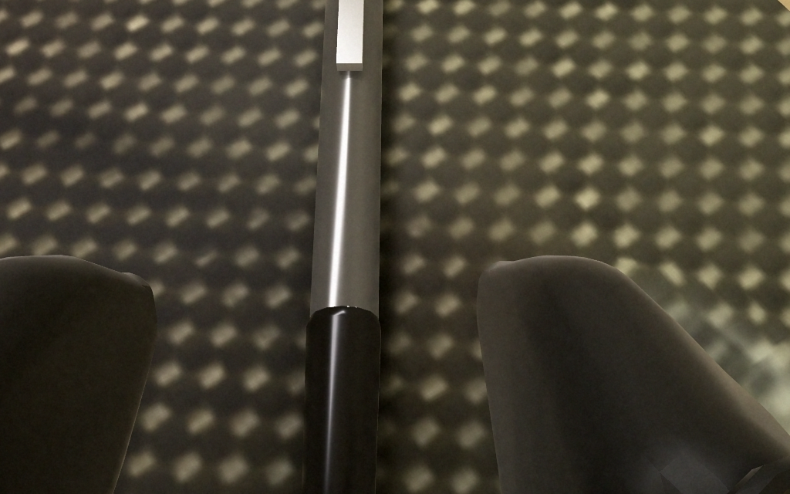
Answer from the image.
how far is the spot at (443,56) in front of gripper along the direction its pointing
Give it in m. About 0.060 meters, forward only.
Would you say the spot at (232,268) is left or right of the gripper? From what I can see, left.
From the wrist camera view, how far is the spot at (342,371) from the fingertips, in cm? roughly 1.8 centimeters
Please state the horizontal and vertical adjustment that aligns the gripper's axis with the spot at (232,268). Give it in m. Shift 0.016 meters left and 0.011 meters down.
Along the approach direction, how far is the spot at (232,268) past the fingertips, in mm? About 30 millimeters, forward only.
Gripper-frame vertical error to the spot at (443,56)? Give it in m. It's 0.015 meters up in the gripper's frame.
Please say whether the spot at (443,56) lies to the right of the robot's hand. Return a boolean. true
